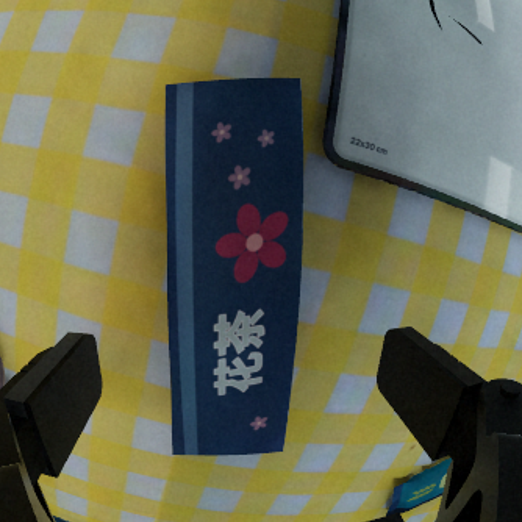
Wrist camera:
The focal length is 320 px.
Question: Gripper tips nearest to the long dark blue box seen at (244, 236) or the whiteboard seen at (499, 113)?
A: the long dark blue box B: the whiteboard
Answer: A

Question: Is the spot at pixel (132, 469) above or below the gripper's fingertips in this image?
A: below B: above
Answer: A

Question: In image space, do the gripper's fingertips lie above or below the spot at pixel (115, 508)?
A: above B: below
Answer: A

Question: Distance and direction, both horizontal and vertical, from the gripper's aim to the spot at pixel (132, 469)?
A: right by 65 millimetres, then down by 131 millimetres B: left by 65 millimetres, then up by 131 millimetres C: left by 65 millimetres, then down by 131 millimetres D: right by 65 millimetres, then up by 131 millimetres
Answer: C

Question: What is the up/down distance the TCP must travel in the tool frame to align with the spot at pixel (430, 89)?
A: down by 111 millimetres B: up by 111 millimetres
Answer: B

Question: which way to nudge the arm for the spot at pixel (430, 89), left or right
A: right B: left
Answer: A

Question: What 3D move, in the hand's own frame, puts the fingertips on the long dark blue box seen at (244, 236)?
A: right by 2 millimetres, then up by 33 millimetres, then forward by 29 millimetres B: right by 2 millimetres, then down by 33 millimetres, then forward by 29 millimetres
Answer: A

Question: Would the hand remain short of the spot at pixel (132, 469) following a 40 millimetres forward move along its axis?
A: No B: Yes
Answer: B

